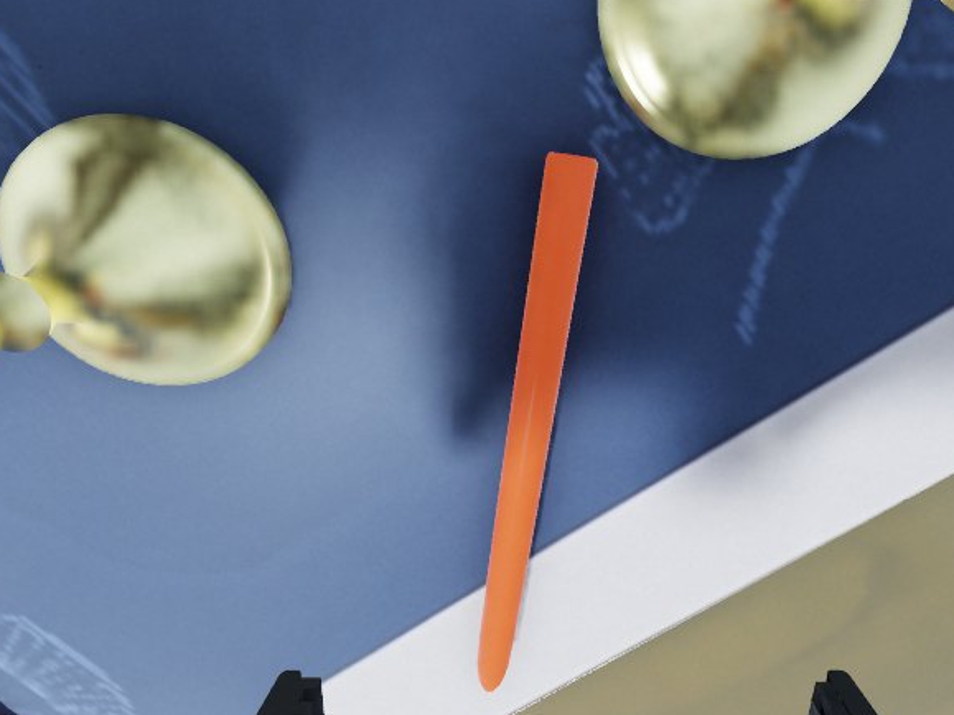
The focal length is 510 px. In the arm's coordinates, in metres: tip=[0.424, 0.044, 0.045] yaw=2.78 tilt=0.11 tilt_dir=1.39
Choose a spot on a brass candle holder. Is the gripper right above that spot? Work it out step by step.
Brass candle holder: at (142, 226)
Going straight down, the gripper lands at: (546, 477)
Offset right in the image ~ -0.086 m
Offset up in the image ~ 0.077 m
Image right, in the arm's axes = (cos(yaw), sin(yaw)) = (cos(2.78), sin(2.78)) = (-0.935, 0.354)
Image up, in the arm's axes = (-sin(yaw), cos(yaw)) = (-0.354, -0.935)
Move = offset right * image right + offset up * image up = -0.086 * (-0.935, 0.354) + 0.077 * (-0.354, -0.935) = (0.053, -0.102) m
New position = tip + move = (0.424, 0.044) + (0.053, -0.102) = (0.477, -0.058) m
Length of the move = sqrt(0.053**2 + (-0.102)**2) = 0.115 m
Lined up (within 0.02 m)? 0.115 >= 0.02, so no
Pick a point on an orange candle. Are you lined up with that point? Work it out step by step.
Orange candle: at (561, 251)
Going straight down, the gripper lands at: (546, 477)
Offset right in the image ~ 0.003 m
Offset up in the image ~ 0.069 m
Image right, in the arm's axes = (cos(yaw), sin(yaw)) = (cos(2.78), sin(2.78)) = (-0.935, 0.354)
Image up, in the arm's axes = (-sin(yaw), cos(yaw)) = (-0.354, -0.935)
Move = offset right * image right + offset up * image up = 0.003 * (-0.935, 0.354) + 0.069 * (-0.354, -0.935) = (-0.027, -0.063) m
New position = tip + move = (0.424, 0.044) + (-0.027, -0.063) = (0.397, -0.019) m
Length of the move = sqrt((-0.027)**2 + (-0.063)**2) = 0.069 m
Lined up (within 0.02 m)? 0.069 >= 0.02, so no
